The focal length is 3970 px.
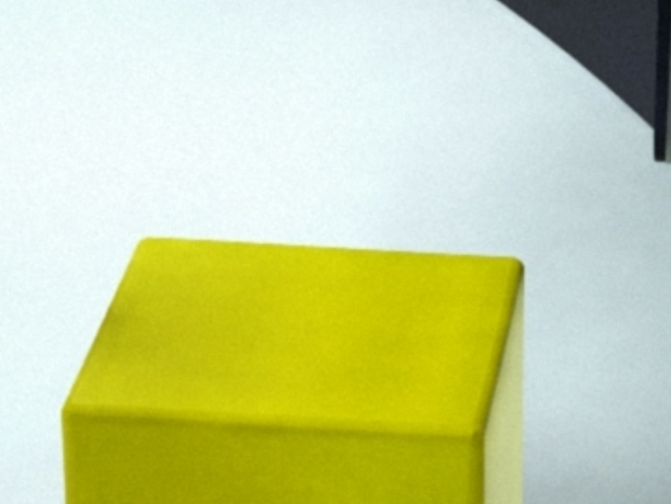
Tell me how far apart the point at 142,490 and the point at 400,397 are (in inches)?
1.25

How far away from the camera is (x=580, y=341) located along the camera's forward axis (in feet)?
1.923

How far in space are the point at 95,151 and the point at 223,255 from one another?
0.164 metres

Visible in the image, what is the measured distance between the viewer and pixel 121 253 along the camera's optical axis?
619 mm

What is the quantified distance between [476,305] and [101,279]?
0.452 feet

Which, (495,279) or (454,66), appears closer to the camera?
(495,279)

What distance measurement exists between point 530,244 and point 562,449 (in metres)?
0.070

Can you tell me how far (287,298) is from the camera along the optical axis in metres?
0.485

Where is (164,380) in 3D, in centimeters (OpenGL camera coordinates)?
(-2.0, -1.5, -46.4)

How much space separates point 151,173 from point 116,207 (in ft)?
0.047

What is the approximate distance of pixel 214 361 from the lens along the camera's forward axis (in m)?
0.469

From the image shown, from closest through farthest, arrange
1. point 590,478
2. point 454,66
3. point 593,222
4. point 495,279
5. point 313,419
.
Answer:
point 313,419 → point 495,279 → point 590,478 → point 593,222 → point 454,66

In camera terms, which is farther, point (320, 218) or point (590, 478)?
point (320, 218)

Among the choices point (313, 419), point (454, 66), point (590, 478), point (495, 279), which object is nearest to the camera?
point (313, 419)

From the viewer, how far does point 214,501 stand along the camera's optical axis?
18.12 inches

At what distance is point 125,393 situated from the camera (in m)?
0.461

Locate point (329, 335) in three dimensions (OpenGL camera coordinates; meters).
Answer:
(-0.001, -0.010, -0.475)

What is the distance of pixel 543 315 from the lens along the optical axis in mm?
595

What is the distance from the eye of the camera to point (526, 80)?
0.681m

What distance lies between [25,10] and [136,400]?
10.54 inches

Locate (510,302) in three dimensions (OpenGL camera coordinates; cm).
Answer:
(2.1, -0.6, -48.4)

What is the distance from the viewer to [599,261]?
2.008 ft

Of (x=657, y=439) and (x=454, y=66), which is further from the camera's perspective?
(x=454, y=66)
